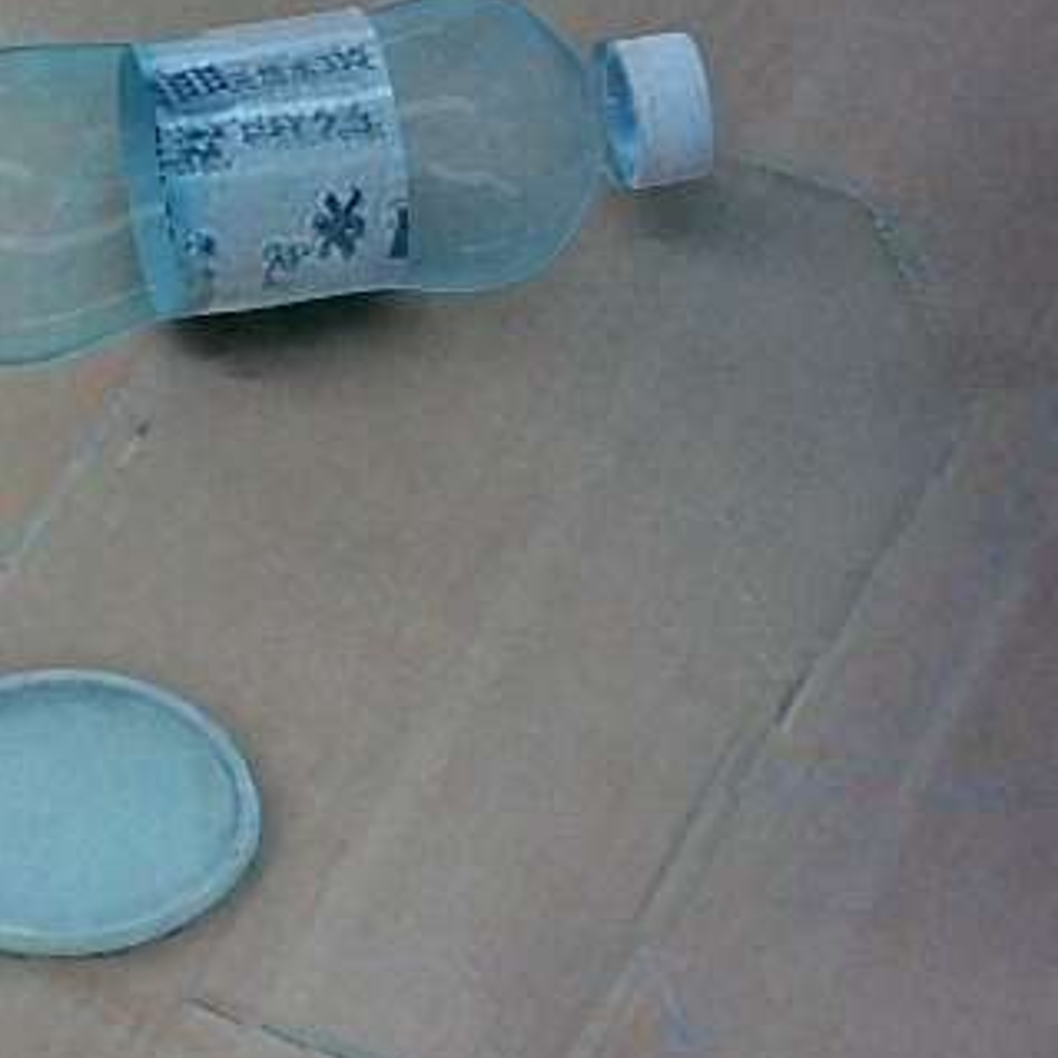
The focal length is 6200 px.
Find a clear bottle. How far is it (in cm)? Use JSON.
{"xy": [306, 160], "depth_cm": 122.4}
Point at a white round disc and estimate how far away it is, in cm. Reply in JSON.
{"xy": [24, 787], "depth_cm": 118.0}
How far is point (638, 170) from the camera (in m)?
1.255
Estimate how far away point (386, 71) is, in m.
1.229
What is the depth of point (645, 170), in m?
1.252
